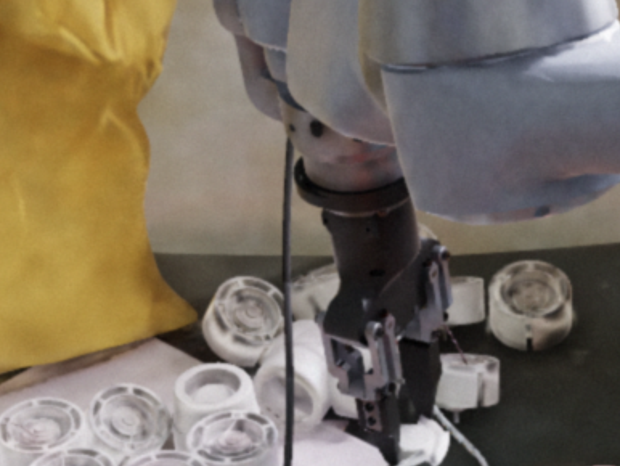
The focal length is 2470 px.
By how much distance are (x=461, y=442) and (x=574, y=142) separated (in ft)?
2.13

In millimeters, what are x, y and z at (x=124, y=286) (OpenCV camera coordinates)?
(-123, 36, 1639)

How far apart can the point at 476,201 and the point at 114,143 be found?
0.64 metres

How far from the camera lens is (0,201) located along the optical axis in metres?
1.51

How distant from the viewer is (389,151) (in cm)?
130.5

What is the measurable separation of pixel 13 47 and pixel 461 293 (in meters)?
0.34

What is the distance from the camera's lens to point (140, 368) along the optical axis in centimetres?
161.1

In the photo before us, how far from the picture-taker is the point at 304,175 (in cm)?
134.0

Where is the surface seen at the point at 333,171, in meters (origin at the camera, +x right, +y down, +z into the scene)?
(0.012, -0.033, 1.315)

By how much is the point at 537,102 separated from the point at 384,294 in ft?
1.65

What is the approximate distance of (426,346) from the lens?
1432mm

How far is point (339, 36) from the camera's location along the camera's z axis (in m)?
1.07

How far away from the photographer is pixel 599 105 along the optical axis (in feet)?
2.81

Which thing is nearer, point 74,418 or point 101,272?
point 74,418

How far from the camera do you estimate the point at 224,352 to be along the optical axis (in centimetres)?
160.0

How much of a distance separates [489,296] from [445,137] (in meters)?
0.69

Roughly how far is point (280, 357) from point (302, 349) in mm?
15

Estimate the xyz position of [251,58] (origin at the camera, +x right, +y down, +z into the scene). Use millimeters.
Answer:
(-31, -93, 1320)

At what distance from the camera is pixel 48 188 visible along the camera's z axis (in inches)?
60.84
